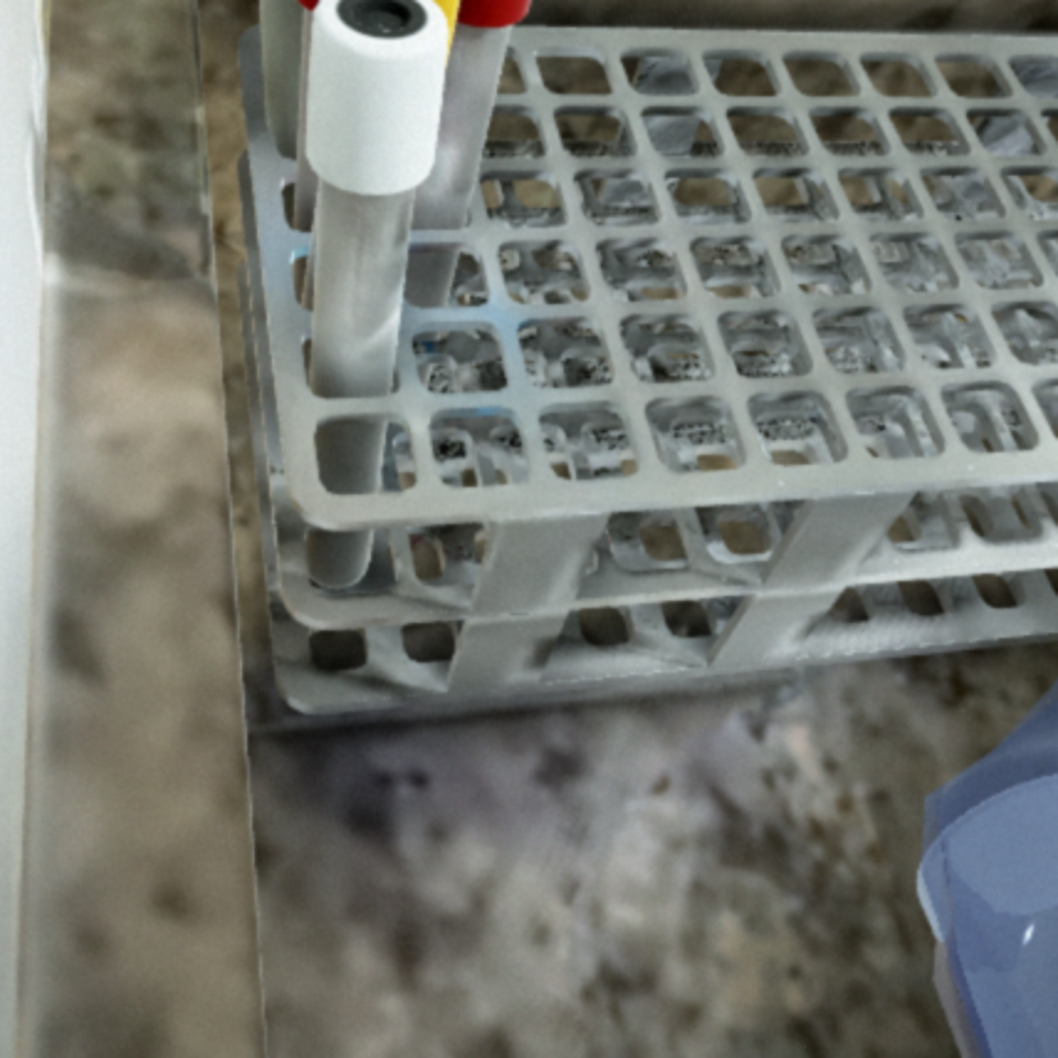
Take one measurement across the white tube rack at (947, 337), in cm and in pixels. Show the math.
True size ≈ 12.0 cm
Edge pixels: (756, 32), (756, 669)
Size in the image = 669 − 32 = 637 px
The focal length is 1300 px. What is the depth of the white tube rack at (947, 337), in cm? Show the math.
Distance from the camera = focal length × true size ÷ size in the image = 1300 × 12.0 ÷ 637 = 24.5 cm
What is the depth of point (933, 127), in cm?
29.3
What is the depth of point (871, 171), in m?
0.234
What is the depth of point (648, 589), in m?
0.207
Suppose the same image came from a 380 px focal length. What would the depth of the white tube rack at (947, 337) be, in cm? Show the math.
Distance from the camera = focal length × true size ÷ size in the image = 380 × 12.0 ÷ 637 = 7.2 cm
